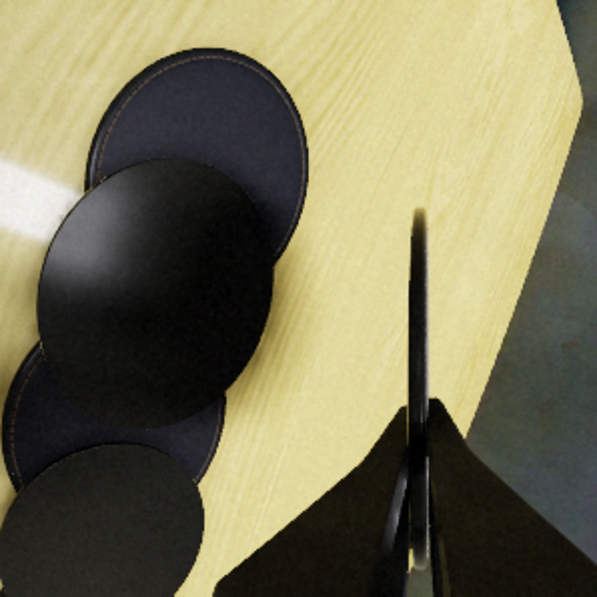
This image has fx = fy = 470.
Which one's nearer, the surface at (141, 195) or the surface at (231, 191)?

the surface at (141, 195)

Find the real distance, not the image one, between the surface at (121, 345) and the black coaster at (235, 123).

approximately 103 mm

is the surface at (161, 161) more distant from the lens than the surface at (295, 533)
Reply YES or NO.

YES

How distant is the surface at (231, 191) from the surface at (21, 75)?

approximately 102 mm

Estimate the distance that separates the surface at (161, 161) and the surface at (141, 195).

approximately 15 mm

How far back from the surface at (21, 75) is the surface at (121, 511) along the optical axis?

approximately 58 mm

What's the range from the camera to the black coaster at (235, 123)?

approximately 195 mm

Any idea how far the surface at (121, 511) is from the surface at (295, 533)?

approximately 167 mm

